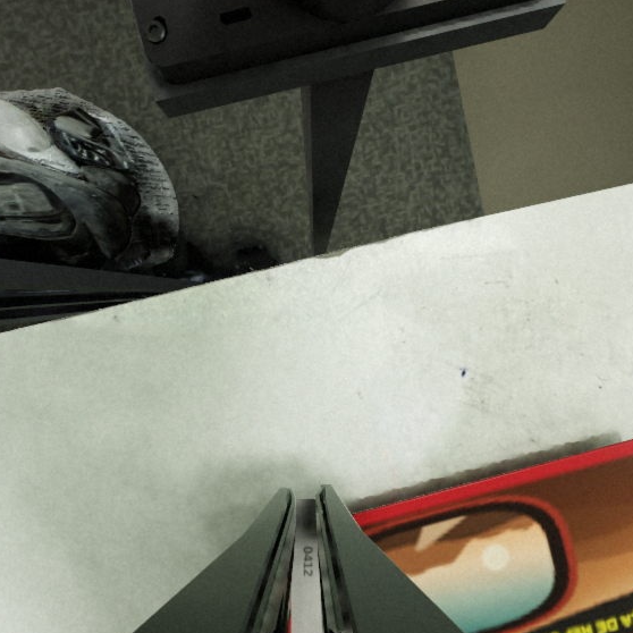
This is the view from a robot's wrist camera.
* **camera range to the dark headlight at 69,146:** 0.86 meters
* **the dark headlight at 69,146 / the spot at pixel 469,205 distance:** 1.75 meters
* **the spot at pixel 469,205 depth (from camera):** 1.29 meters
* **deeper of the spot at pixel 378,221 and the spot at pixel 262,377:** the spot at pixel 378,221
